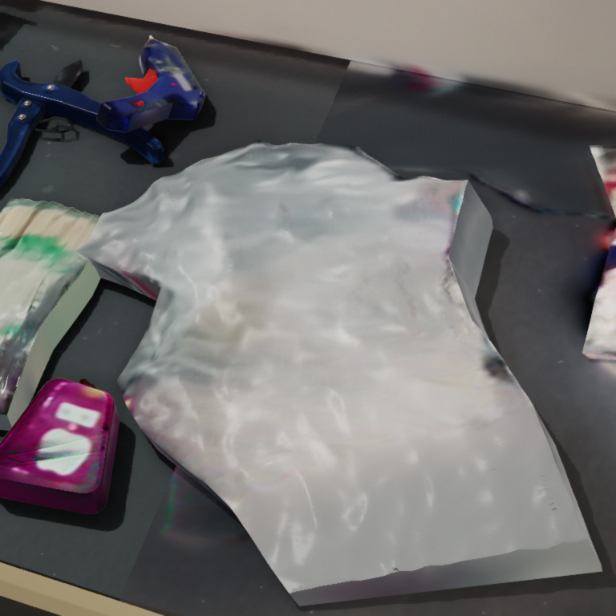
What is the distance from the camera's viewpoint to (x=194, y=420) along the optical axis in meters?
1.177

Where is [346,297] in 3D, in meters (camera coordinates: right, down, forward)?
(0.030, -0.008, 1.237)

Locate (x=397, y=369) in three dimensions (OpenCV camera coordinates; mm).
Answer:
(68, 47, 1186)

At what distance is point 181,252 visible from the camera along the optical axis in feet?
4.192

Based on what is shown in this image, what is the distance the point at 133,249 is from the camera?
1298mm

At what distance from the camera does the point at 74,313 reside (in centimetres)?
128.9

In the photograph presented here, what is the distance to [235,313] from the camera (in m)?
1.238

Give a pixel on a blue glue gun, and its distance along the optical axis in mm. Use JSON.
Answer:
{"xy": [181, 95], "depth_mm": 1447}

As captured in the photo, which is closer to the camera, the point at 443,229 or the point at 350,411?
the point at 350,411

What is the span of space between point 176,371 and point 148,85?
0.361 m

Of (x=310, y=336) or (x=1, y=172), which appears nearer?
(x=310, y=336)

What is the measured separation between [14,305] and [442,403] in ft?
1.182

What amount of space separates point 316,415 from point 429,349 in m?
0.105

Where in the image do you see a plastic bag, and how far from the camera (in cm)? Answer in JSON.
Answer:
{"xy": [399, 401], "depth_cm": 116.9}

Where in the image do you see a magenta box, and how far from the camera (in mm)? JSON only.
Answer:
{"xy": [60, 466], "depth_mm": 1150}

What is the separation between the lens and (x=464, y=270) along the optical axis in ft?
4.236

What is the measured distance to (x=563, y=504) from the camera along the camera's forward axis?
111.5 cm

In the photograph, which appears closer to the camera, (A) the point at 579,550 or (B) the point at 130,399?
(A) the point at 579,550

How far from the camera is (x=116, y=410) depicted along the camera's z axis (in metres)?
1.204

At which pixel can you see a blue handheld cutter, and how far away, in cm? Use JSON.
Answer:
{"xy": [43, 99], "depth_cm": 146.4}

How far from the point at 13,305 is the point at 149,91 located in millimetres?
280
